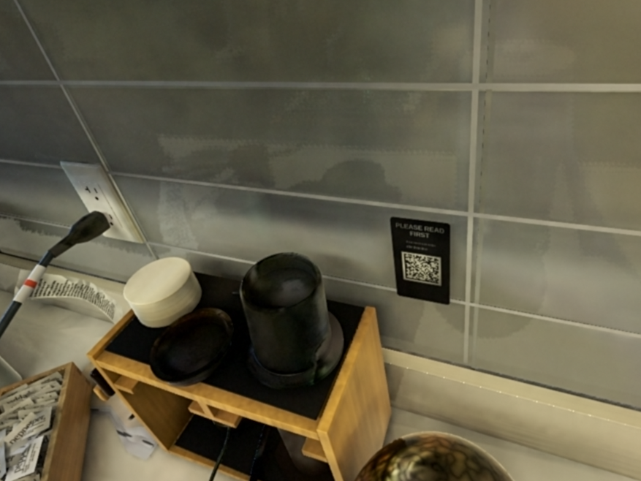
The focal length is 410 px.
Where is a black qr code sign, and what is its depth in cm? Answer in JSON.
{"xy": [429, 267], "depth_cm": 36.6}
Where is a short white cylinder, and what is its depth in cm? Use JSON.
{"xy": [167, 284], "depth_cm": 40.3}
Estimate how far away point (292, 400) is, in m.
0.324
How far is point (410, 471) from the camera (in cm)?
30.2
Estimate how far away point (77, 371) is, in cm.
55.3
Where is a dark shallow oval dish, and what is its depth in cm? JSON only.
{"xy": [183, 356], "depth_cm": 36.9}
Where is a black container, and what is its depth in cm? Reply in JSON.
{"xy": [277, 340], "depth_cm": 31.4}
